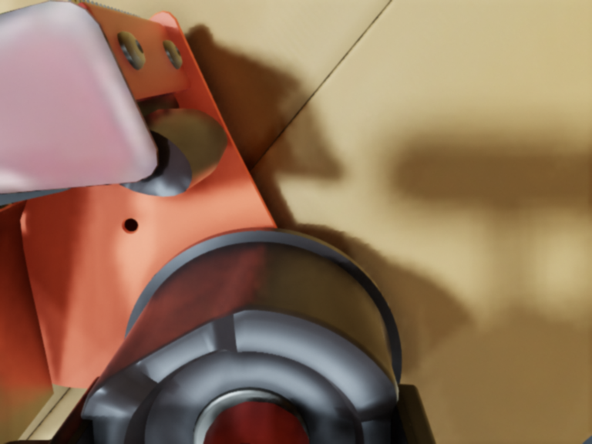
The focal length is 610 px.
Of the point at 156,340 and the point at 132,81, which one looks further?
the point at 156,340

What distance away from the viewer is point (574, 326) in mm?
198

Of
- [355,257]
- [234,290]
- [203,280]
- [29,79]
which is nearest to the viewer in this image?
[29,79]

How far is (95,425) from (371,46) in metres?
0.123

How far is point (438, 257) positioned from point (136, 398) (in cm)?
10.4

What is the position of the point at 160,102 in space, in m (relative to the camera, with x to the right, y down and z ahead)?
(-0.033, -0.029, 0.147)

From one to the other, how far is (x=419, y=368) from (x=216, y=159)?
0.352 ft

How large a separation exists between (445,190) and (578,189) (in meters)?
0.040

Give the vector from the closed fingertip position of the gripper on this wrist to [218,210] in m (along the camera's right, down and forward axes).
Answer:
(-0.012, -0.052, 0.015)

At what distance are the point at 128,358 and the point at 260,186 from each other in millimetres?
72

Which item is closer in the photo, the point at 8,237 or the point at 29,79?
the point at 29,79

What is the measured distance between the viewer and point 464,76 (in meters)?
0.178

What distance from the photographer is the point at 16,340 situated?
17.1 cm

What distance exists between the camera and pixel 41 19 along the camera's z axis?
107mm

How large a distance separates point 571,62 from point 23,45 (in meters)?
0.144

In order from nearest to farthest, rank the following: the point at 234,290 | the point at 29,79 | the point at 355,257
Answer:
the point at 29,79 < the point at 234,290 < the point at 355,257

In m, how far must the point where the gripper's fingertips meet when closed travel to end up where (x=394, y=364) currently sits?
0.043

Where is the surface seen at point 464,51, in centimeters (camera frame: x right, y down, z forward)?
(4.8, -4.9, 17.6)

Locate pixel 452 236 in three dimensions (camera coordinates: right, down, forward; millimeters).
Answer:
(49, 4, 191)

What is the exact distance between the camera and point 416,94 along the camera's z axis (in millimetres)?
180

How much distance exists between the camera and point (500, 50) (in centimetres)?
17.6

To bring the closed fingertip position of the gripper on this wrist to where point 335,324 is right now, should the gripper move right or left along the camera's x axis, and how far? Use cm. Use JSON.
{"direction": "right", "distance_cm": 1.8}

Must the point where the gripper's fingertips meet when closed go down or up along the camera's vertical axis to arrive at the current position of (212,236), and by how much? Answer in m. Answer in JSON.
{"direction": "up", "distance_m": 0.044}

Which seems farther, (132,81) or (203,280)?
(203,280)

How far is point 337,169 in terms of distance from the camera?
18.7cm

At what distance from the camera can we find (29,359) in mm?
177

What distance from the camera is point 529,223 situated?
0.189 m
